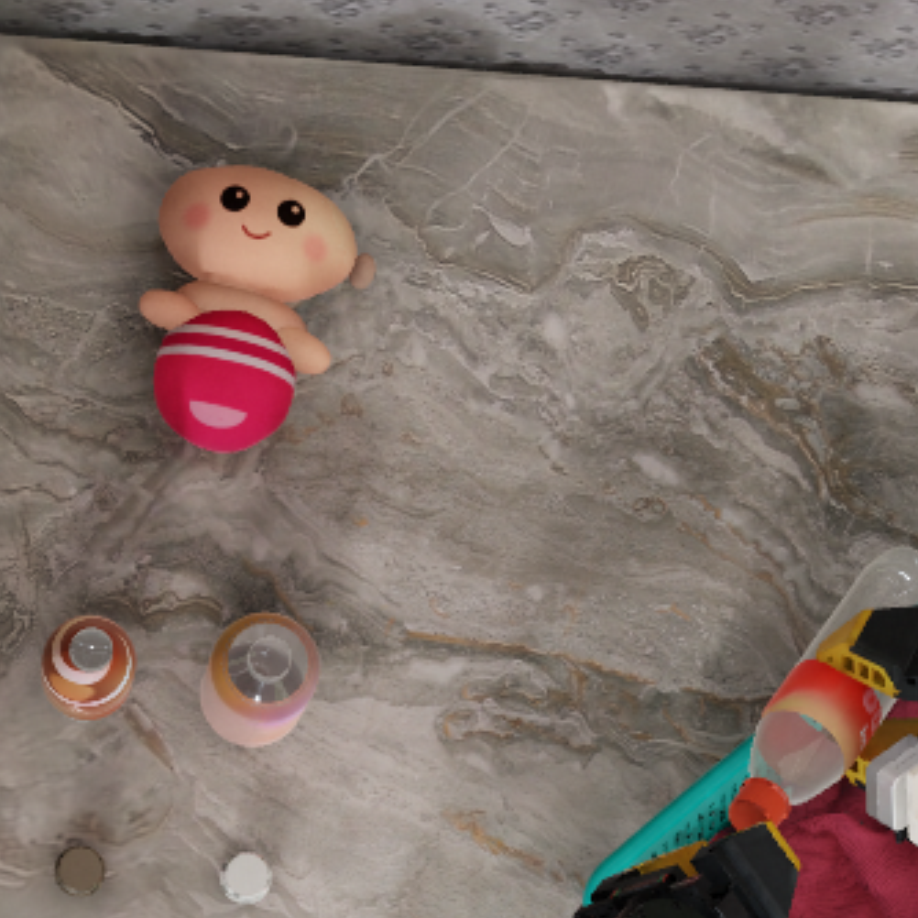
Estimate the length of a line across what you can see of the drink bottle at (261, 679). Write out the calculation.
Real span ≈ 6.5 cm
Endpoints: (209, 660), (310, 698)
Apparent span = √((310 − 209)² + (698 − 660)²) = 108 px
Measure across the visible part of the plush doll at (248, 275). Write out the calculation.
Real span ≈ 17.4 cm
Endpoints: (170, 428), (297, 181)
Apparent span = √((297 − 170)² + (428 − 181)²) = 278 px
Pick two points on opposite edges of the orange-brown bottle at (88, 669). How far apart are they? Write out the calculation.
Real span ≈ 5.7 cm
Endpoints: (41, 669), (133, 669)
Apparent span = 133 − 41 = 92 px
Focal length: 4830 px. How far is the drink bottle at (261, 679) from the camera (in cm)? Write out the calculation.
Depth = focal length × real span / apparent span = 4830 × 6.5 / 108 = 290.7 cm
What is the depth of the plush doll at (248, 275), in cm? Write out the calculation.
Depth = focal length × real span / apparent span = 4830 × 17.4 / 278 = 302.3 cm
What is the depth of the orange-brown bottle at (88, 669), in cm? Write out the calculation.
Depth = focal length × real span / apparent span = 4830 × 5.7 / 92 = 299.2 cm
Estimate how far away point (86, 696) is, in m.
2.94
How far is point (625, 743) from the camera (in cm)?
310.0
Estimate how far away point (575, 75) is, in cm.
317.7
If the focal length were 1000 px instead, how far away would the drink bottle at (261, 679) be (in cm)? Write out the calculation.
Depth = focal length × real span / apparent span = 1000 × 6.5 / 108 = 60.2 cm
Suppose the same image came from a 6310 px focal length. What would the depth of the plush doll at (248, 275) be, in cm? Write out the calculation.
Depth = focal length × real span / apparent span = 6310 × 17.4 / 278 = 394.9 cm
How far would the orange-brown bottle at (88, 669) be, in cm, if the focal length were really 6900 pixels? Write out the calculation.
Depth = focal length × real span / apparent span = 6900 × 5.7 / 92 = 427.5 cm
